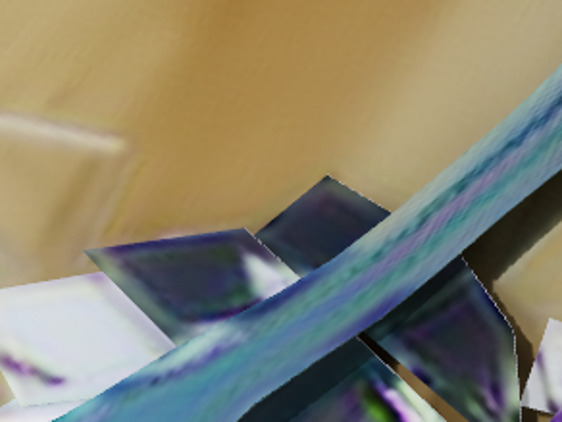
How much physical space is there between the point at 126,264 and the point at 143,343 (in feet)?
0.044

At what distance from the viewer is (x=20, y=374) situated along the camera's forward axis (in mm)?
333

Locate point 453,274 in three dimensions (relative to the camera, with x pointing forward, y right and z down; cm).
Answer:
(33.6, 2.7, 1.0)

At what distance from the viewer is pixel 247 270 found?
33.8 cm

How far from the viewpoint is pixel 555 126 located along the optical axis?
1.143 ft

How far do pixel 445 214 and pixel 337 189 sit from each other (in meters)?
0.023

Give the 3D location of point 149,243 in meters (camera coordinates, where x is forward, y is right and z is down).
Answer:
(0.343, -0.021, 0.005)

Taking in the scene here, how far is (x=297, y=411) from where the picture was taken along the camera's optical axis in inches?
12.74

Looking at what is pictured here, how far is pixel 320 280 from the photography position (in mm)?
328

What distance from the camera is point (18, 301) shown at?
0.341 m

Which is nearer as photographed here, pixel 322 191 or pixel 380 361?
pixel 380 361

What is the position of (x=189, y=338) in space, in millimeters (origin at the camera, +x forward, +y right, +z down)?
(331, -14, 20)

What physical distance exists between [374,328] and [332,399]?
13mm

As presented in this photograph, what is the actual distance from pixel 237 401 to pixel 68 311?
0.039m

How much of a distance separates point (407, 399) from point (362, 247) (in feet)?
0.081

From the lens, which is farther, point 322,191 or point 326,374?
point 322,191

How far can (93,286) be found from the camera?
0.343 m

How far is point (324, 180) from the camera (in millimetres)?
354

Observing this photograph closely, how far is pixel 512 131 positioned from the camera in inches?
13.61

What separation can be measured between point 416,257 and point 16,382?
0.213 ft
